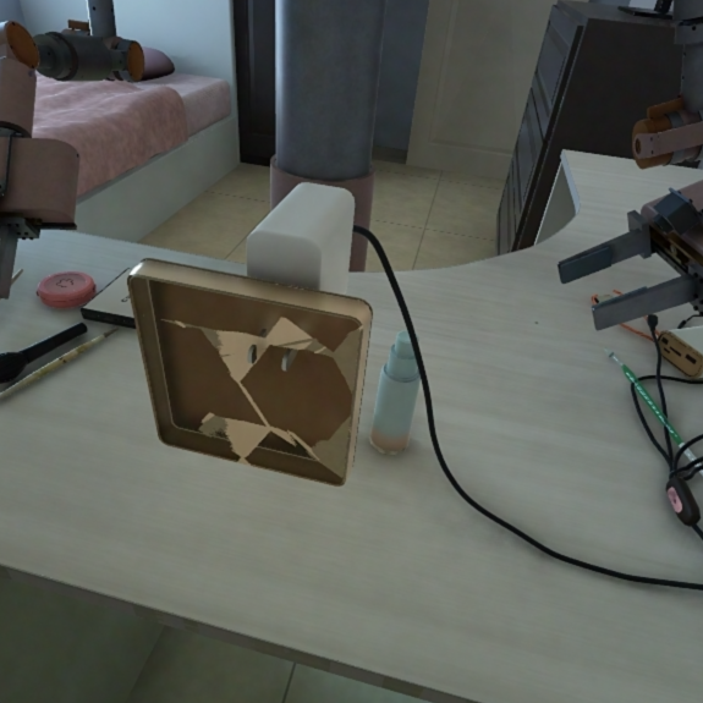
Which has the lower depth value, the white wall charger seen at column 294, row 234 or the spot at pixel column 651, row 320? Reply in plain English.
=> Between the spot at pixel column 651, row 320 and the white wall charger seen at column 294, row 234, the nearer to the camera turns out to be the white wall charger seen at column 294, row 234.
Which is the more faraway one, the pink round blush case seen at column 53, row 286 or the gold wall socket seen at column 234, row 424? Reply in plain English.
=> As for the pink round blush case seen at column 53, row 286 and the gold wall socket seen at column 234, row 424, the farther away is the pink round blush case.
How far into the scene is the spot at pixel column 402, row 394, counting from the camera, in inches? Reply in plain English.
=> The spot at pixel column 402, row 394 has a depth from the camera of 16.4 in.
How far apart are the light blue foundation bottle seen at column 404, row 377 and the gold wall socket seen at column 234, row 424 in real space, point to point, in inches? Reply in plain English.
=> Straight-line distance, the light blue foundation bottle seen at column 404, row 377 to the gold wall socket seen at column 234, row 424: 8.5 in.
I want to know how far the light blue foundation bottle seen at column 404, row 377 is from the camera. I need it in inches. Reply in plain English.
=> In camera coordinates, the light blue foundation bottle seen at column 404, row 377 has a depth of 16.2 in.
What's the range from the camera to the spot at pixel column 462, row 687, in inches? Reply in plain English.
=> The camera is separated from the spot at pixel column 462, row 687 by 12.3 in.
